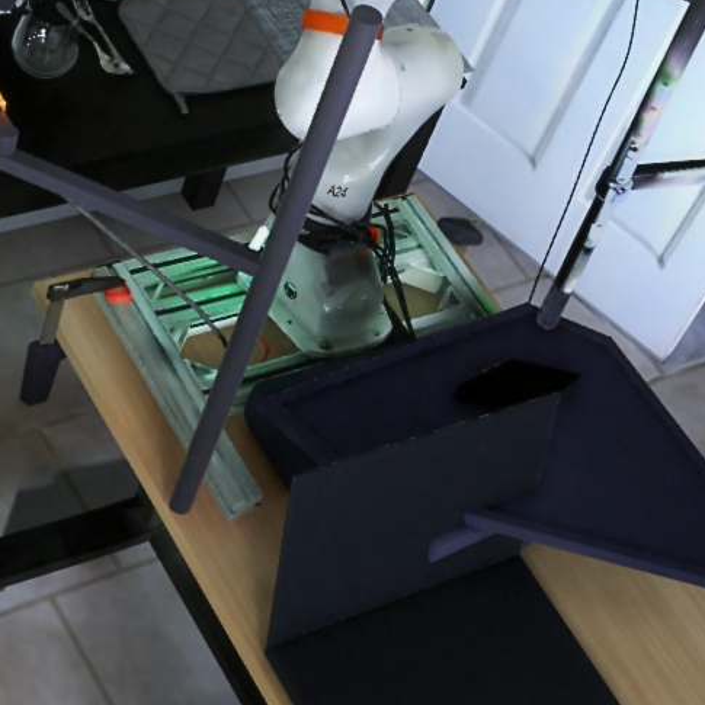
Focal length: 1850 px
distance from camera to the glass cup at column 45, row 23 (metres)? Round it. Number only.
2.5
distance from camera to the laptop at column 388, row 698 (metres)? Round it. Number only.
2.1
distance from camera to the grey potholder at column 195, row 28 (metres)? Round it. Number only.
2.8
